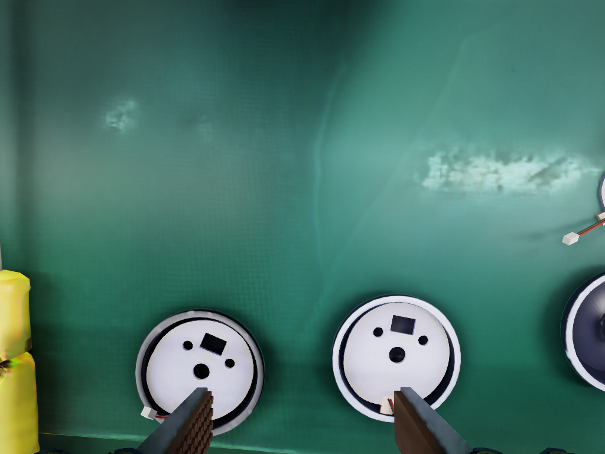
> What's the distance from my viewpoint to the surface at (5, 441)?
18 centimeters, roughly.
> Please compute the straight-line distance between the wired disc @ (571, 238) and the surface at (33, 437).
About 29 centimeters apart.
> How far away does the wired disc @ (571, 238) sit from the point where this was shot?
About 18 centimeters from the camera.
